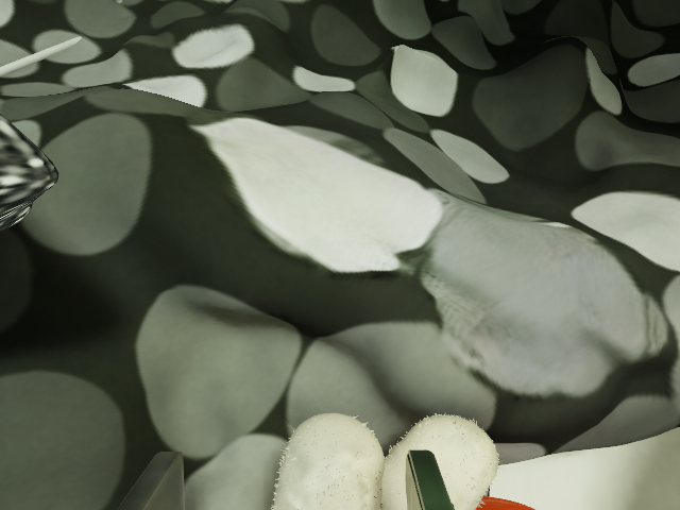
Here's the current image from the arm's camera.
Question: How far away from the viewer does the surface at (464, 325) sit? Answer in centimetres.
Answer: 21.8 cm.

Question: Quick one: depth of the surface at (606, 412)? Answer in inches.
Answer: 10.1 in.

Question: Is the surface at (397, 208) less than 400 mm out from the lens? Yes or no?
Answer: Yes.

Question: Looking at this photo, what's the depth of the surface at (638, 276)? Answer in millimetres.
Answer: 284 mm.

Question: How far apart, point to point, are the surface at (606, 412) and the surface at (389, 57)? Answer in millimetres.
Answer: 287 mm.

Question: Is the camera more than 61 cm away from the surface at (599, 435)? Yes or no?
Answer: No.

